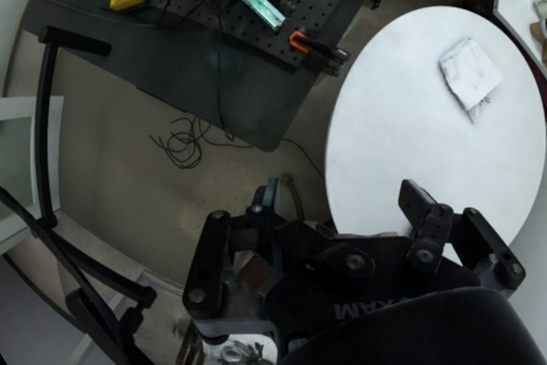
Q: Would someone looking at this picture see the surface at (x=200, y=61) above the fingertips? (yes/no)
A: Yes.
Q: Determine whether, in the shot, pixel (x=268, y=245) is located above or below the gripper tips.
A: In the shot, pixel (x=268, y=245) is below the gripper tips.
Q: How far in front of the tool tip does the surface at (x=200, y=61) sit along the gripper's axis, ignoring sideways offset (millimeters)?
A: Around 273 mm forward.
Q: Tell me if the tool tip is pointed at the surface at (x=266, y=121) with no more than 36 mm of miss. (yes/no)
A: no
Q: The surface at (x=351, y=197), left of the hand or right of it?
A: Right, as far as I can tell.
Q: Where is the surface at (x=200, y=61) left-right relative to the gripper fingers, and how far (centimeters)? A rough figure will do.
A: 21 cm to the left to line up with the surface at (x=200, y=61).
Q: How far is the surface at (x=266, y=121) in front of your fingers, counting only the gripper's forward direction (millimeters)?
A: It's 258 mm.
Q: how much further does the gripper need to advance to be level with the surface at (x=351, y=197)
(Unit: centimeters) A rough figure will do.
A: Around 34 cm to go.
